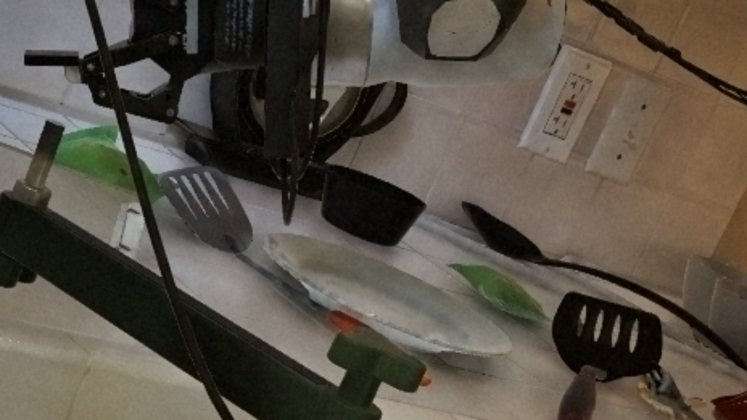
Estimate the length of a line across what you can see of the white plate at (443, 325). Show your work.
Actual span ≈ 20.4 cm
Opposite edges: (262, 239), (498, 357)
Apparent span = √((498 - 262)² + (357 - 239)²) = 264 px
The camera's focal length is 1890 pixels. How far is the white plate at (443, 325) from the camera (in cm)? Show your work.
Depth = focal length × actual span / apparent span = 1890 × 20.4 / 264 = 146.0 cm
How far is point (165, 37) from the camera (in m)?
1.249
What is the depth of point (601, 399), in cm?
153.8
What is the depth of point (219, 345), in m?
0.744
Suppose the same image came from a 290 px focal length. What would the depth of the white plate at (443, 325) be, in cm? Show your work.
Depth = focal length × actual span / apparent span = 290 × 20.4 / 264 = 22.4 cm
